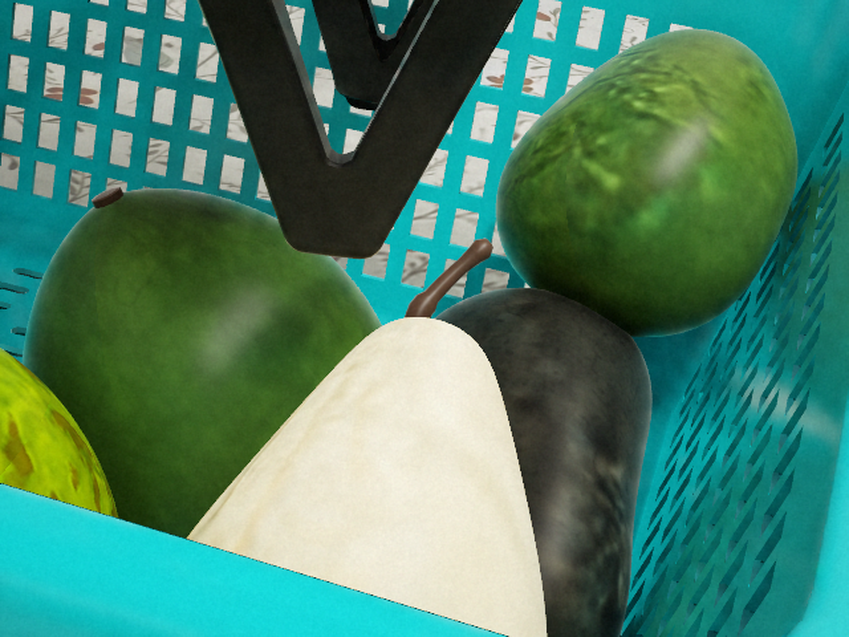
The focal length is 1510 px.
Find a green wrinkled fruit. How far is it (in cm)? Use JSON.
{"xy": [638, 175], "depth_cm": 28.8}
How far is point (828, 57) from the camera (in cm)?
33.8
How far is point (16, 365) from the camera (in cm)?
24.3
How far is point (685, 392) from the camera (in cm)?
35.6
